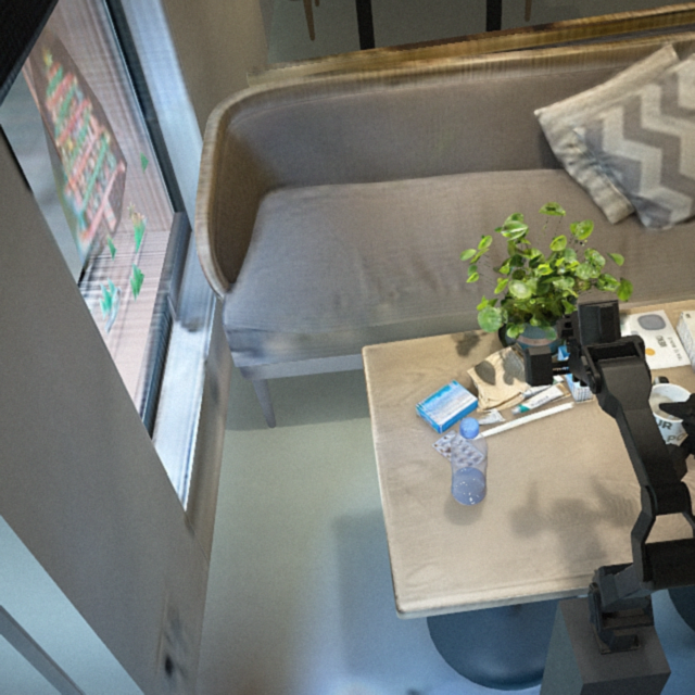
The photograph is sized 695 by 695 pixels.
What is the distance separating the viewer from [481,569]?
1.39 meters

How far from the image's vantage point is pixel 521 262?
160.8 centimetres

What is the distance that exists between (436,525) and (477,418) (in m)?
0.25

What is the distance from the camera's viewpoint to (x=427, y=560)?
141.4 centimetres

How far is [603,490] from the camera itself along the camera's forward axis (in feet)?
4.84

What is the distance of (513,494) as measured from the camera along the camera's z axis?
4.884 feet

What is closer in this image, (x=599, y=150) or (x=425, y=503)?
(x=425, y=503)

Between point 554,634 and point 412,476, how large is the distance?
0.38 meters

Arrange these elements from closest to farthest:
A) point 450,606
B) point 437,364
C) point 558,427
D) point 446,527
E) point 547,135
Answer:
point 450,606 → point 446,527 → point 558,427 → point 437,364 → point 547,135

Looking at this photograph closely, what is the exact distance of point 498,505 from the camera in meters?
1.48

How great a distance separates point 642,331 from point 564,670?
29.38 inches

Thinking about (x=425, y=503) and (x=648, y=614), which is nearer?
(x=648, y=614)

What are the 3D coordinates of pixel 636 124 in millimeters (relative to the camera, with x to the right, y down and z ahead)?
(833, -643, 2276)

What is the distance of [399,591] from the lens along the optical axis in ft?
4.53

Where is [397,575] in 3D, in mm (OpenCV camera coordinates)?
(90, 403, 1401)

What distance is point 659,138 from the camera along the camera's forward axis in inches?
88.74

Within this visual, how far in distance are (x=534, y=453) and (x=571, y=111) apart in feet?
4.17
